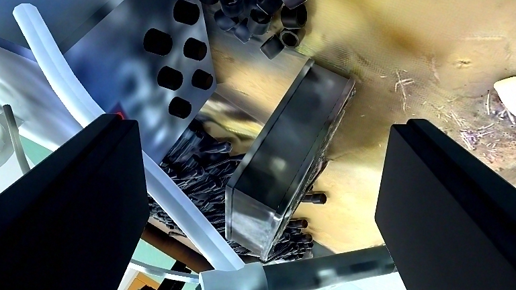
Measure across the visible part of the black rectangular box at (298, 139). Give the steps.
True span: about 14.9 cm
Edge pixels: (235, 242), (338, 75)
Span in the image = sqrt((338 - 235)^2 + (242 - 75)^2) = 196 px
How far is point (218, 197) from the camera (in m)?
0.480
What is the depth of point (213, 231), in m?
0.155
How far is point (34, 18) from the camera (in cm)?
16.9
